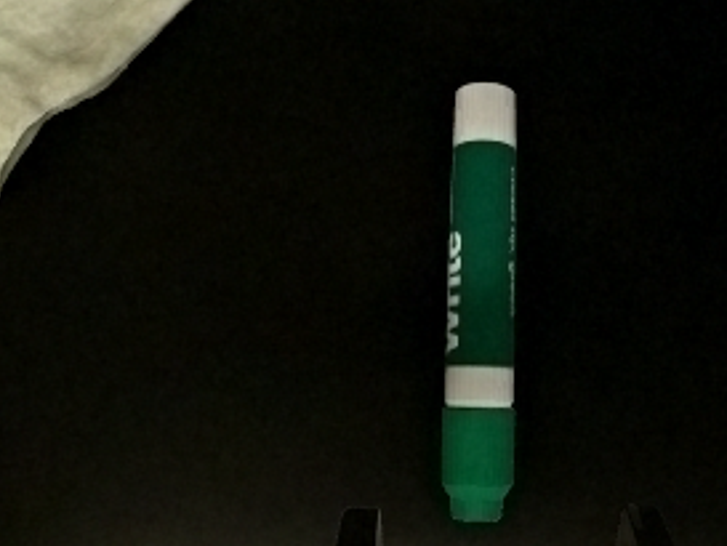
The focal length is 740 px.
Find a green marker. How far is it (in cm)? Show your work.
Location: (491, 334)
Endpoints: (477, 409), (485, 82)
Span in pixels = √((485 - 477)² + (409 - 82)²) = 327 px
Actual span ≈ 9.3 cm
Depth = focal length × actual span / span in pixels = 740 × 9.3 / 327 = 21.0 cm
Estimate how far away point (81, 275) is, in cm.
21.8
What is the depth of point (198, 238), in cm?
22.0
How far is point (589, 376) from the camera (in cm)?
21.8
